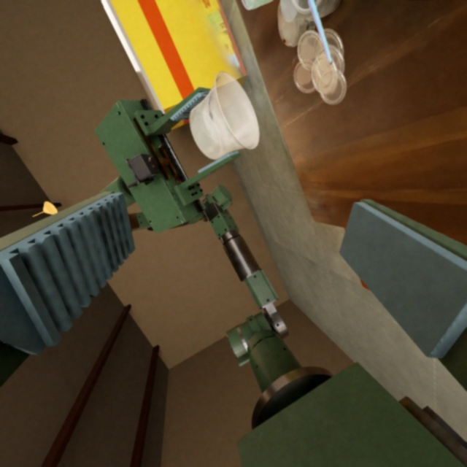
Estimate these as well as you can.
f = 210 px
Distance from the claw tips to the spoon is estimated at 36.5 cm.
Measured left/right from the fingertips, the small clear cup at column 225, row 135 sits 0.9 cm to the left.
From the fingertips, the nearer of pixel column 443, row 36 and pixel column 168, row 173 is pixel column 168, row 173.
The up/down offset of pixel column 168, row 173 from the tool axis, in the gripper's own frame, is 1.4 cm down.
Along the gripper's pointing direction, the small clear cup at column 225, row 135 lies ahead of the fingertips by 13.5 cm.
